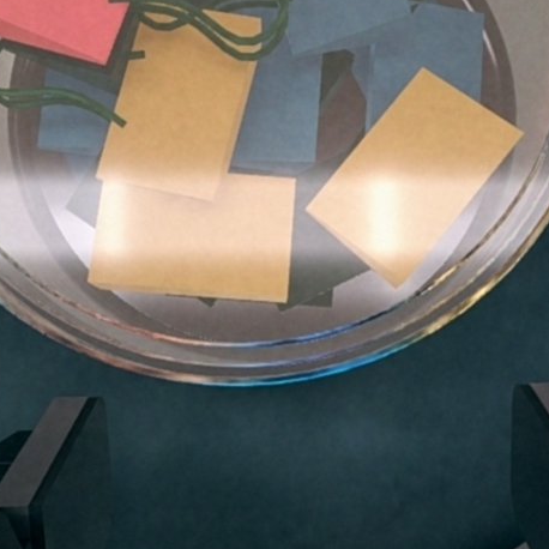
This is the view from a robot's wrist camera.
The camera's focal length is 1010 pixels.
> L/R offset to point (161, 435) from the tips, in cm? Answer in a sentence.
To be in line with point (161, 435), the fingertips should slide 3 cm left.
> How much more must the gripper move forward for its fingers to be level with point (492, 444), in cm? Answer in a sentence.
Along where the gripper points, the separation between its tips and point (492, 444) is 3 cm.
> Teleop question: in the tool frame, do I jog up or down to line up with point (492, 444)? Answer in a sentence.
To aim directly at point (492, 444), the end effector must shift, in its own frame, down.
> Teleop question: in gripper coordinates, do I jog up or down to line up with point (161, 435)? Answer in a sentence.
For pointing at point (161, 435), the required vertical shift in the gripper's frame is down.
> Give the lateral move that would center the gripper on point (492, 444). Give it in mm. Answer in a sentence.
Compared with the fingertips, point (492, 444) sits off to the side by 35 mm right.
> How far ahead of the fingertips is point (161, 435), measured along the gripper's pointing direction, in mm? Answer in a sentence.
To be level with point (161, 435), the gripper must still advance 32 mm.
